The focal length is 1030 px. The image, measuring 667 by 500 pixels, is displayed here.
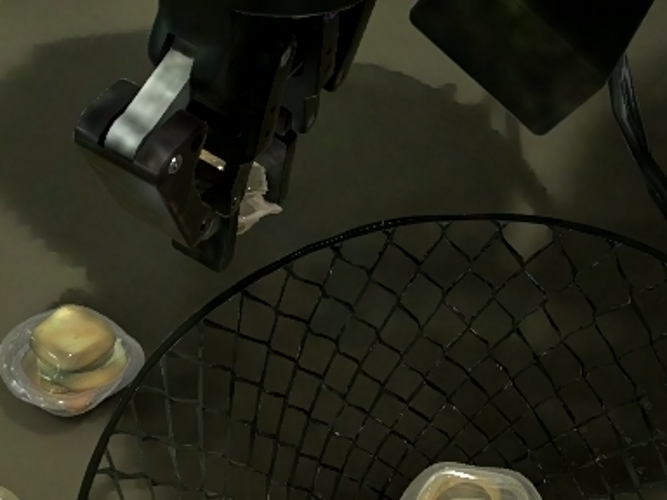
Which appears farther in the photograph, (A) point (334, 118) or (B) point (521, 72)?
(A) point (334, 118)

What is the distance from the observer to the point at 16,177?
0.433 metres

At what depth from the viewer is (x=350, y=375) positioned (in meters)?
0.365

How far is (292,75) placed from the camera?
328mm

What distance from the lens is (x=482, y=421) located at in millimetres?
353

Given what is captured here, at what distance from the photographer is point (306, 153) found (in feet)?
1.456

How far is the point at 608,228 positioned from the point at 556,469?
116 millimetres

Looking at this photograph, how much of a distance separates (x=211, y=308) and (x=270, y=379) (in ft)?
0.386

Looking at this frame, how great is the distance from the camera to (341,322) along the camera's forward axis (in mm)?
382

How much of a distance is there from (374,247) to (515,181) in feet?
0.231

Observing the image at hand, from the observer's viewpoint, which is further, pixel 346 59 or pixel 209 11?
pixel 346 59

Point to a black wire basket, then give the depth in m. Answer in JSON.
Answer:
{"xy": [92, 467], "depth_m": 0.220}

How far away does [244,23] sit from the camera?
0.866 feet

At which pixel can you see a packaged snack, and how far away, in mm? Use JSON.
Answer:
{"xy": [58, 351], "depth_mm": 327}

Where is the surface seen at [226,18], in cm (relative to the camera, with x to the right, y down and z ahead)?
(-2.6, -5.7, 25.5)

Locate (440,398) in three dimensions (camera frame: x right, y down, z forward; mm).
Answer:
(37, 51, 359)

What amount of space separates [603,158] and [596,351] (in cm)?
10.4

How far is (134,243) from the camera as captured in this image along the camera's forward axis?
1.338 feet

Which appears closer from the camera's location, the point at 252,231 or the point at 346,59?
the point at 346,59
